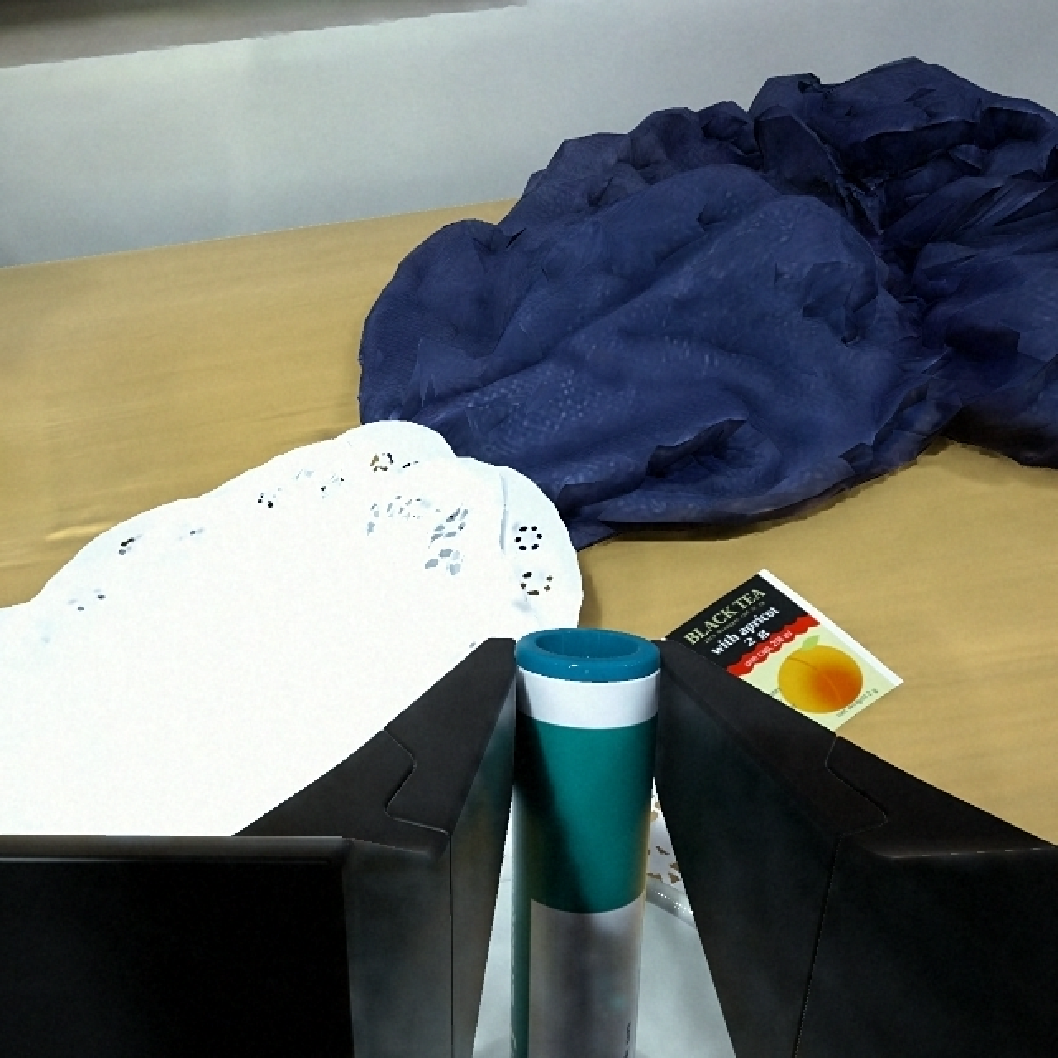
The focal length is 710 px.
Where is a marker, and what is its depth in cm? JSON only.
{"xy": [571, 966], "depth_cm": 8.8}
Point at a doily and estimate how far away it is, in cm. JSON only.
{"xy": [557, 614], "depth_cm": 25.1}
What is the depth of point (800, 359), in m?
0.322
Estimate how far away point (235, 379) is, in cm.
43.2
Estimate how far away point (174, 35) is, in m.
0.543
